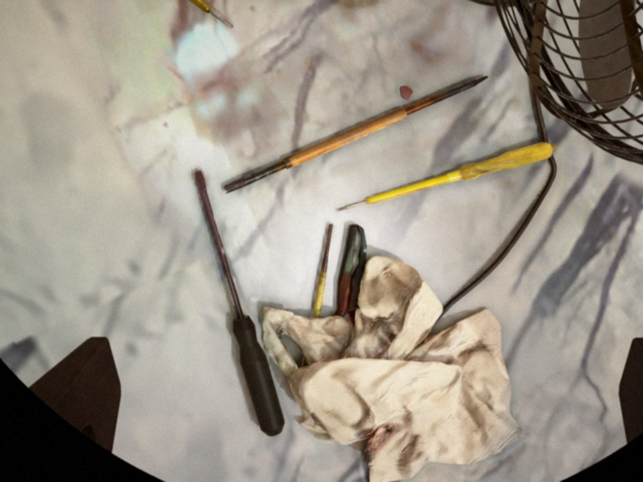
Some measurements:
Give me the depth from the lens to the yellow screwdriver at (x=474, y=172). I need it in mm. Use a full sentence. The range from the camera to the yellow screwdriver at (x=474, y=172) is 788 mm.
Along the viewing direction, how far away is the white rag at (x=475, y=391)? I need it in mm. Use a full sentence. Seen from the camera, the white rag at (x=475, y=391) lies at a depth of 836 mm.
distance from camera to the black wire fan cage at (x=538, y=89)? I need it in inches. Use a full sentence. From the viewpoint of this photo, the black wire fan cage at (x=538, y=89) is 21.1 in away.
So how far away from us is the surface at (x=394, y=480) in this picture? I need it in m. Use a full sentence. The surface at (x=394, y=480) lies at roughly 0.843 m from the camera.
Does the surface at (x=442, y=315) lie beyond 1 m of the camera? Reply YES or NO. NO
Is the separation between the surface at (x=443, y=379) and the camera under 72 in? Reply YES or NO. YES
